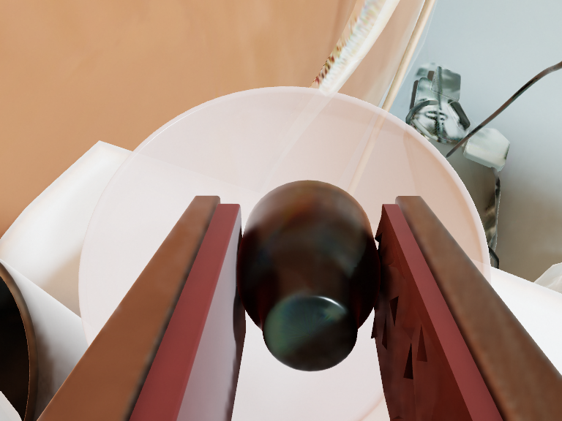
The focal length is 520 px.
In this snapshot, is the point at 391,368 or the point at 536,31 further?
the point at 536,31

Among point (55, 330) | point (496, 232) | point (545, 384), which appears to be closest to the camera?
point (545, 384)

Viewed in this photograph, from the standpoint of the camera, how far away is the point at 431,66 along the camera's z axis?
104.5 cm

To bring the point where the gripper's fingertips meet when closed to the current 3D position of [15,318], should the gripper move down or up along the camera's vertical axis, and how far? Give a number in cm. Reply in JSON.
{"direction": "down", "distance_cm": 2.0}

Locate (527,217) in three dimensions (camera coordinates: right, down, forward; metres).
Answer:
(0.429, 0.012, 0.904)

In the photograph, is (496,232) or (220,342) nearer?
(220,342)

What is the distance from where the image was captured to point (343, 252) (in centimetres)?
6.1

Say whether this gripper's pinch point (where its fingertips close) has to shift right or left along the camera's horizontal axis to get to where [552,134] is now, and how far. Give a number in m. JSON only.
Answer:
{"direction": "right", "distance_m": 0.504}

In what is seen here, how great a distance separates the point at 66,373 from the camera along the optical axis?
93 mm

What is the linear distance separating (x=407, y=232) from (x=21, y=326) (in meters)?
0.12

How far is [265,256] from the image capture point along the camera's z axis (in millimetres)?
62

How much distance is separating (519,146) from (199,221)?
101.4 centimetres

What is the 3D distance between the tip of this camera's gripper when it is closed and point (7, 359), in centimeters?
10.0

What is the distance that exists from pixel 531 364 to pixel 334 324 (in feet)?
0.07

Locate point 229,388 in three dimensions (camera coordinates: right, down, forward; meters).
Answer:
(-0.006, 0.021, 0.060)

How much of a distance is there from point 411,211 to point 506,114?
3.385ft

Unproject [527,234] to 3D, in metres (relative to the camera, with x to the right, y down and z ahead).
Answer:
(0.424, 0.042, 0.891)

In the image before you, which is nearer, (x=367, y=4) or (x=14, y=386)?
(x=367, y=4)

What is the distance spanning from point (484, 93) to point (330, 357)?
106.2cm

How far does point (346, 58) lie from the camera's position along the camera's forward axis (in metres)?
0.08

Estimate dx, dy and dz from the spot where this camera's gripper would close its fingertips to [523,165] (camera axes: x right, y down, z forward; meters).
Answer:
(0.438, -0.091, 0.871)

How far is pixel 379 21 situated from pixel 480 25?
1150mm

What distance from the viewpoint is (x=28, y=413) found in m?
0.08

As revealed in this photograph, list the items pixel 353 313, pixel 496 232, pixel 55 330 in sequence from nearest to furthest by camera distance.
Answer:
pixel 353 313
pixel 55 330
pixel 496 232

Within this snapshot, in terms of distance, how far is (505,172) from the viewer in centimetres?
94.1

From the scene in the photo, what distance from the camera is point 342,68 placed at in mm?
88

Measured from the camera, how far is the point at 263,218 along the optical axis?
66 mm
